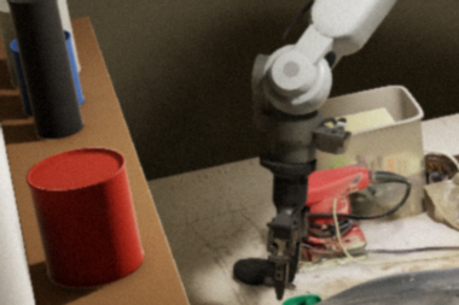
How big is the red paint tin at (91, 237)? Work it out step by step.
Real size: about 16.0 cm
Edges: (71, 150), (102, 285)
Size in pixels = sqrt((102 - 71)^2 + (285 - 150)^2) = 139 px
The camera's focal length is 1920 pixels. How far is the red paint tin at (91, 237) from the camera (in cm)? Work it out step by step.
Distance from the camera = focal length * real size / size in pixels = 1920 * 16.0 / 139 = 221.0 cm
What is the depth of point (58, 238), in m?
2.093
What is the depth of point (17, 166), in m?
2.444
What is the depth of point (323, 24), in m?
2.579
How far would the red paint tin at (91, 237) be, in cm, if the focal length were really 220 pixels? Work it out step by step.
Distance from the camera = focal length * real size / size in pixels = 220 * 16.0 / 139 = 25.3 cm
